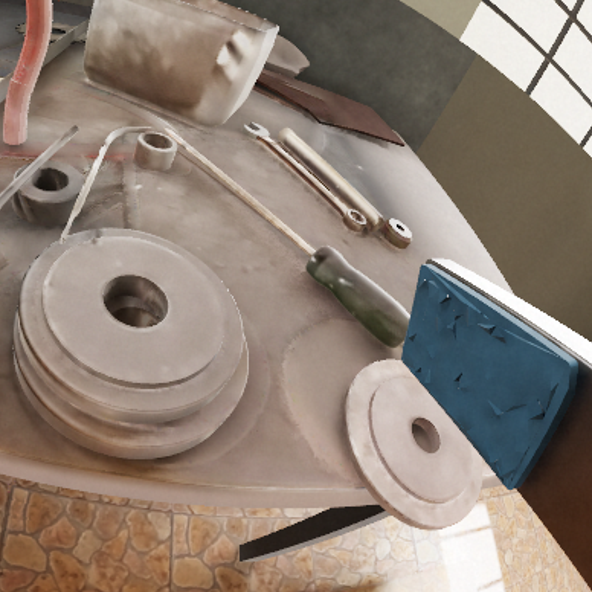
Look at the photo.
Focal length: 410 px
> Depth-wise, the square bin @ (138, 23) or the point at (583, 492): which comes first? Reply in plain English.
The point at (583, 492) is closest.
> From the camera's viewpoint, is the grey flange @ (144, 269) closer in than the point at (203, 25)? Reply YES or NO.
YES
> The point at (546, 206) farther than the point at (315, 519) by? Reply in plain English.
About 363 millimeters further away.
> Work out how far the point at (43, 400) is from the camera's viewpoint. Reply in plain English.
Its depth is about 124 millimeters.
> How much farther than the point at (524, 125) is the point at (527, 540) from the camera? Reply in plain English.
Close to 431 millimeters.
